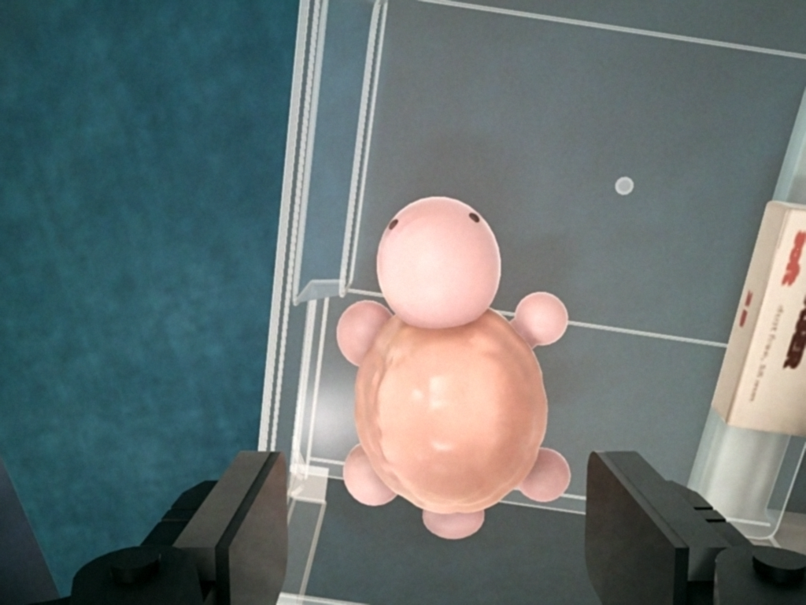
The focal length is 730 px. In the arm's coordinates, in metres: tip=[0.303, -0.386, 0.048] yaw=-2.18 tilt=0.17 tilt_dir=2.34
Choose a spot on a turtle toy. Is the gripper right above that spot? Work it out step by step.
Turtle toy: pixel (468, 435)
Where the gripper would land: (435, 388)
Gap right in the image ≈ 0.007 m
Gap up in the image ≈ -0.010 m
Image right, in the arm's axes = (cos(yaw), sin(yaw)) = (cos(-2.18), sin(-2.18)) = (-0.572, -0.820)
Image up, in the arm's axes = (-sin(yaw), cos(yaw)) = (0.820, -0.572)
Move = gap right · image right + gap up · image up = 0.007 · (-0.572, -0.820) + (-0.010) · (0.820, -0.572) = (-0.012, 0.000) m
Target = tip + move = (0.303, -0.386) + (-0.012, 0.000) = (0.291, -0.386) m
Length of the move = √((-0.012)² + 0.000²) = 0.012 m
Lined up (within 0.02 m)? 0.012 < 0.02, so yes
